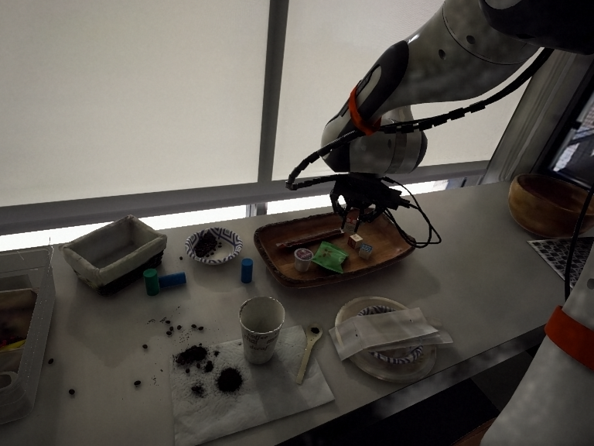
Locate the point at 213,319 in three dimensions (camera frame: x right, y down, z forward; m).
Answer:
(-0.186, 0.214, 0.733)

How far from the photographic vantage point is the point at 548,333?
0.759ft

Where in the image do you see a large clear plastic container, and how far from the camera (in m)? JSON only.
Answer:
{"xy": [39, 265], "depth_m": 0.702}

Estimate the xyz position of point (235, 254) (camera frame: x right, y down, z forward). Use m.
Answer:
(-0.161, 0.082, 0.862)

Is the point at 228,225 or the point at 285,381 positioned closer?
the point at 285,381

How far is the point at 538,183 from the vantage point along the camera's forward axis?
1.321 meters

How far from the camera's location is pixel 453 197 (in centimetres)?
139.1

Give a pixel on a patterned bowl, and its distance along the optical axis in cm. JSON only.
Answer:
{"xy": [229, 247], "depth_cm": 93.4}

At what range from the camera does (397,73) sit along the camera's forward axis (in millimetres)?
394

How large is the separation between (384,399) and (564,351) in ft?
1.668

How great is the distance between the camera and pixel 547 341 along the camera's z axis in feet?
0.776

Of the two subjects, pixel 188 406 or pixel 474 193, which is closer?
pixel 188 406

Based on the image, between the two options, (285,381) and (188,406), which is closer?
(188,406)

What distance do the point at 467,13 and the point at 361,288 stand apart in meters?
0.670

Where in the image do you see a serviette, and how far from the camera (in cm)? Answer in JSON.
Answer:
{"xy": [276, 385], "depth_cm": 62.5}

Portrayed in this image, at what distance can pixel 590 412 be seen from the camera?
18.5 cm

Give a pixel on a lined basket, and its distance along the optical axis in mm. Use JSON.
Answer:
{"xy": [92, 255], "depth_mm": 802}

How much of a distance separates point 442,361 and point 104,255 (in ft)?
2.748

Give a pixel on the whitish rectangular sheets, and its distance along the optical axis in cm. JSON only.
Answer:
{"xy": [376, 326], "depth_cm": 72.1}

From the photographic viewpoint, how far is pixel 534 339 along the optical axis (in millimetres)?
896

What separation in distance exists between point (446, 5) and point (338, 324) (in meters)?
0.607

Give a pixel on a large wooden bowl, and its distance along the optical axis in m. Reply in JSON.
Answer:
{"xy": [541, 214], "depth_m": 1.129}

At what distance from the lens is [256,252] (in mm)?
936
